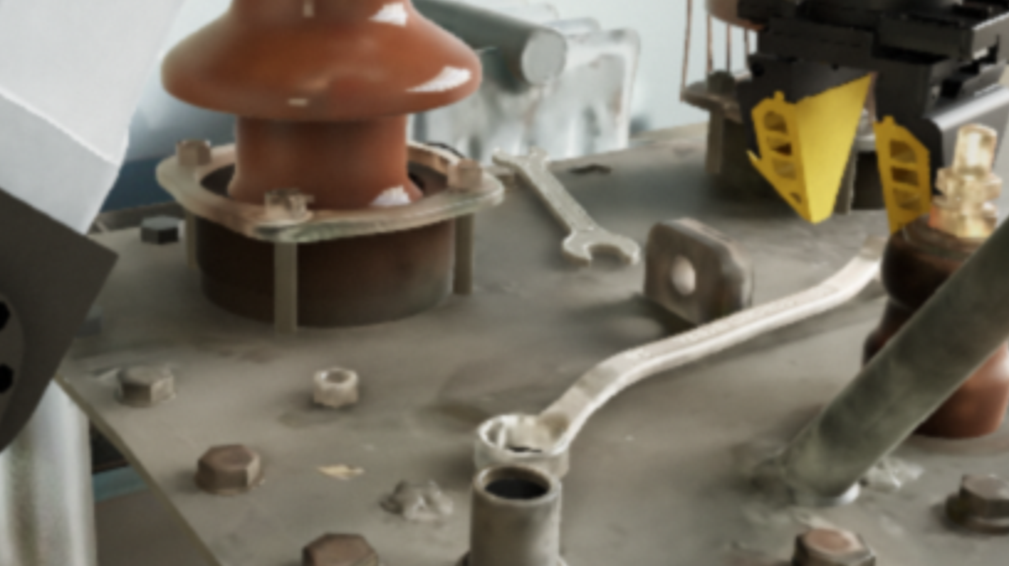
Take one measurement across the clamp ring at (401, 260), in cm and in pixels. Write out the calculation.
Real size ≈ 13.0 cm
Opposite edges: (185, 239), (474, 235)
Size in pixels = √((474 − 185)² + (239 − 235)²) = 289 px
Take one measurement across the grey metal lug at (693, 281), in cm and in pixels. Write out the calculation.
Real size ≈ 3.8 cm
Opposite edges: (678, 313), (718, 232)
Size in pixels = √((718 − 678)² + (313 − 232)²) = 90 px
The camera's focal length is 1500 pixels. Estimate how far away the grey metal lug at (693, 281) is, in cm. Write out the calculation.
Distance from the camera = focal length × real size ÷ size in pixels = 1500 × 3.8 ÷ 90 = 63.3 cm
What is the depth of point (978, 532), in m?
0.46
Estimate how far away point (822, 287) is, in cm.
61.1
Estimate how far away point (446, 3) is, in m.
1.20
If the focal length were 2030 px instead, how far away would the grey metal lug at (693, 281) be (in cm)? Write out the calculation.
Distance from the camera = focal length × real size ÷ size in pixels = 2030 × 3.8 ÷ 90 = 85.7 cm
